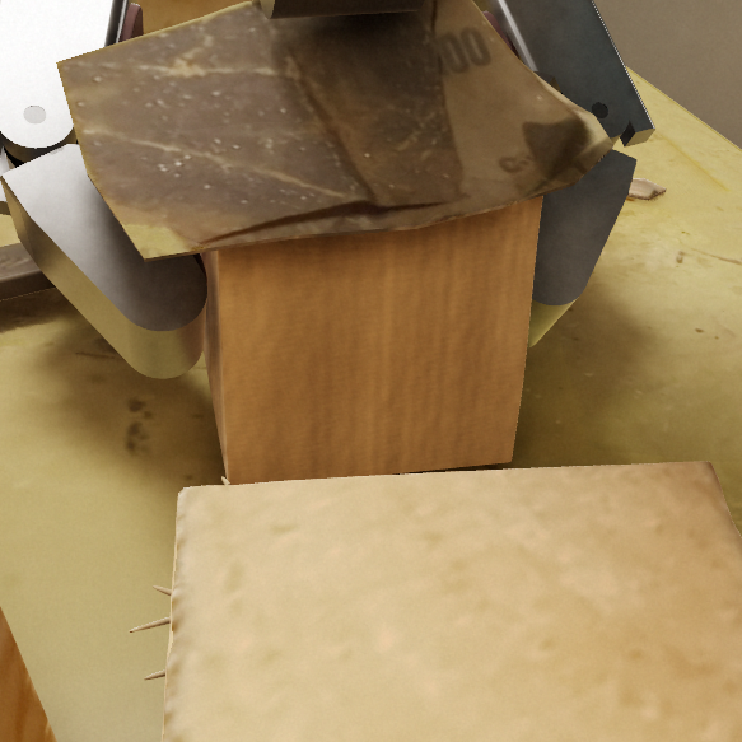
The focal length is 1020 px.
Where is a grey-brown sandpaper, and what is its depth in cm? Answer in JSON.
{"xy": [350, 94], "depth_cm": 22.7}
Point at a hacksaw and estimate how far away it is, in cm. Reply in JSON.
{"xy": [21, 278], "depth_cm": 29.1}
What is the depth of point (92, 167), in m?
0.208
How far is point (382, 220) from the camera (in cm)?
20.5
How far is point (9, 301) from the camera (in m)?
0.307
